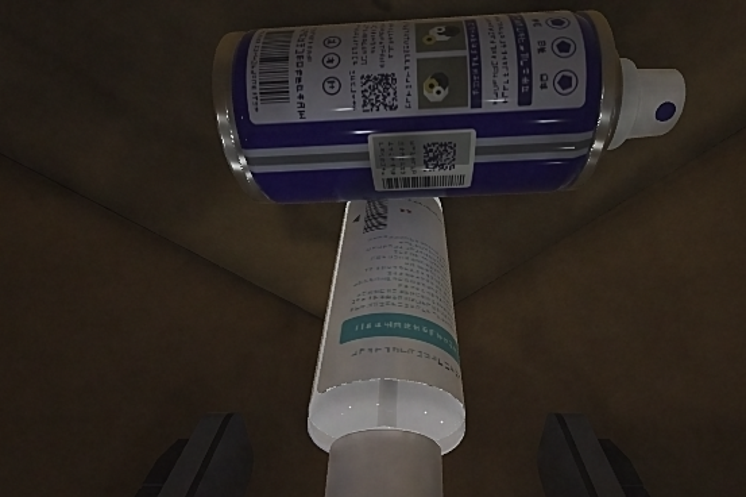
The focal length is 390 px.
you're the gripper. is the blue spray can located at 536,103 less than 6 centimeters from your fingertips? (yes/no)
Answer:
No.
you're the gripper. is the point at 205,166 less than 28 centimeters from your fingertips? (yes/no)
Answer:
Yes.
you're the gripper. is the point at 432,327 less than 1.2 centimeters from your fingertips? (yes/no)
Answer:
No.
